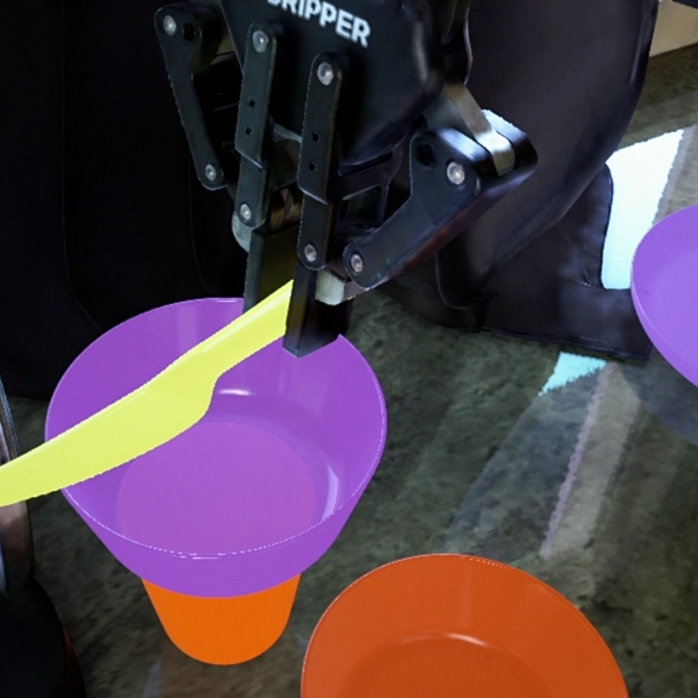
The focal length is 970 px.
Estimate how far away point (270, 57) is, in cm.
27.3
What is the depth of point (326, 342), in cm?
33.3
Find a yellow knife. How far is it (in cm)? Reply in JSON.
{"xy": [72, 459], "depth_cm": 28.4}
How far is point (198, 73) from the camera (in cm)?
30.9
